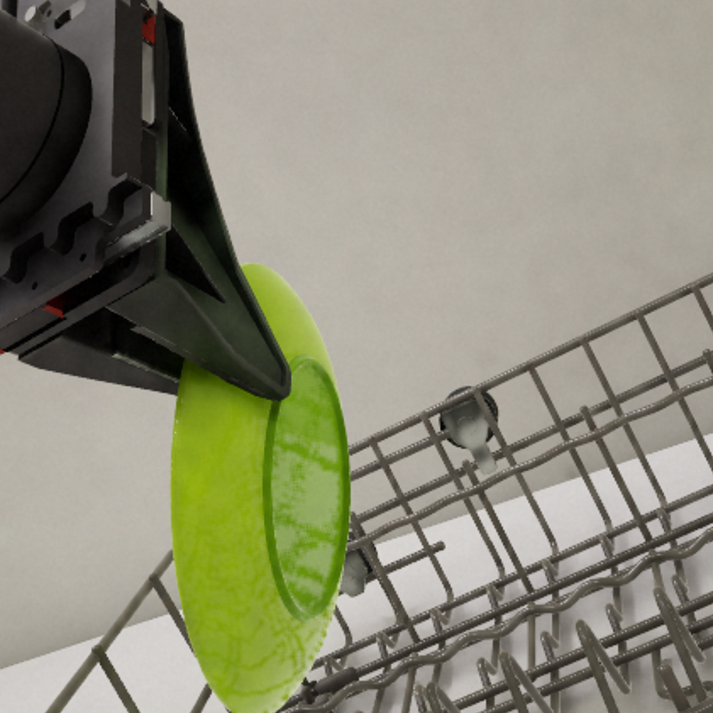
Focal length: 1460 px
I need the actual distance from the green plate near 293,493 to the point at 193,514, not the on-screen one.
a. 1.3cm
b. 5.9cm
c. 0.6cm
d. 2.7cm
b
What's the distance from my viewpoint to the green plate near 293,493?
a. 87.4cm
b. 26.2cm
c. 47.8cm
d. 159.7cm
c
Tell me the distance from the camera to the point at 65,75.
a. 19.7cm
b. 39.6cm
b
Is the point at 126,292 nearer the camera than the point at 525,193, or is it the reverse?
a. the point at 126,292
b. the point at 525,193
a
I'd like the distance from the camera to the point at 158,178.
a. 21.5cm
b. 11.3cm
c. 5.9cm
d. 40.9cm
d
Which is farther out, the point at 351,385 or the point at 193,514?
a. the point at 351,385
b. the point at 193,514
a
